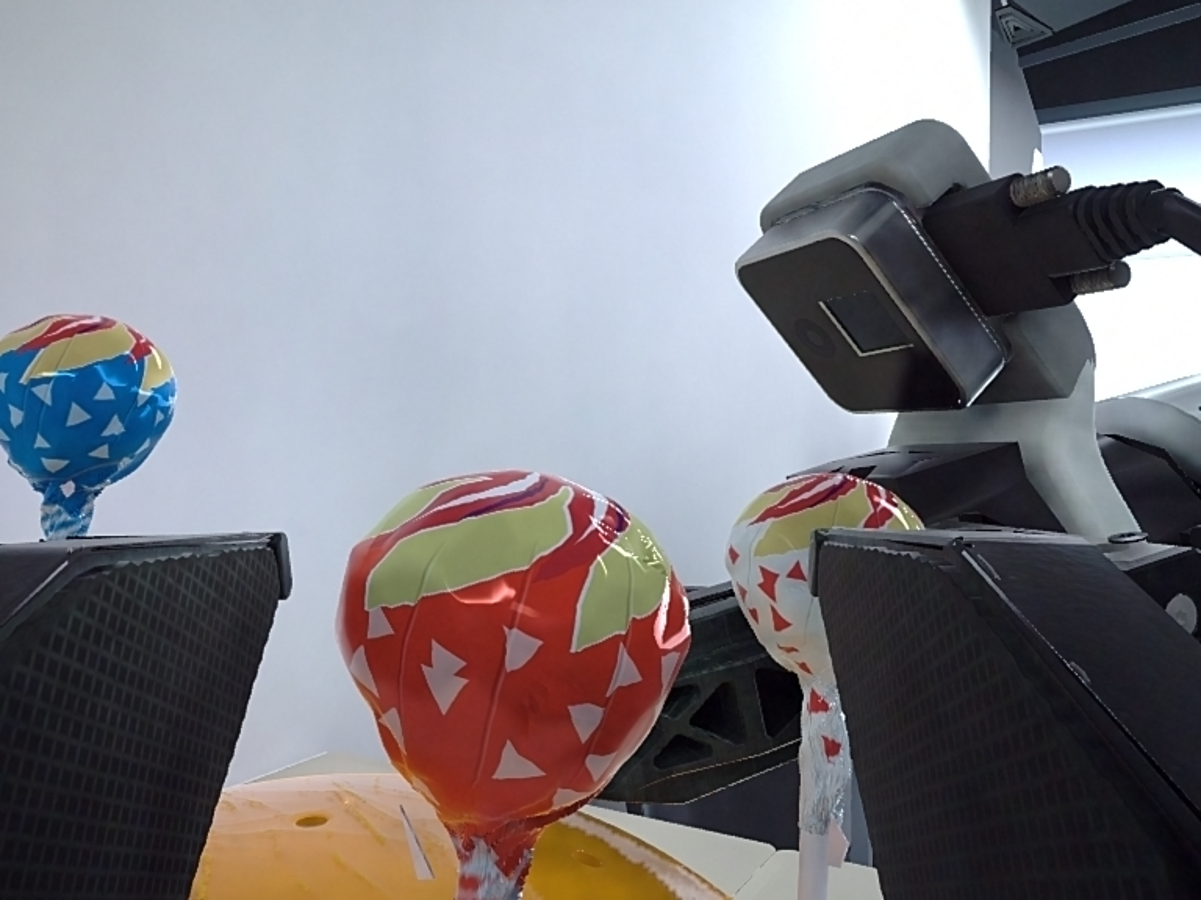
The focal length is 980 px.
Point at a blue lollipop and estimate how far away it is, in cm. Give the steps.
Pixel: (77, 428)
Edges: (88, 315), (88, 529)
Size in pixels = 529 - 315 = 214 px
Actual size ≈ 3.0 cm
Distance = focal length · actual size / size in pixels = 980 · 3.0 / 214 = 13.7 cm
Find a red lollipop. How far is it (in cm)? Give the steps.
Pixel: (473, 588)
Edges: (445, 478), (594, 798)
Size in pixels = √((594 - 445)² + (798 - 478)²) = 353 px
Actual size ≈ 2.5 cm
Distance = focal length · actual size / size in pixels = 980 · 2.5 / 353 = 6.9 cm
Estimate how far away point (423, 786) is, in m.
0.07
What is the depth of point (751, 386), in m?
1.82
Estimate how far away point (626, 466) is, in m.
1.39
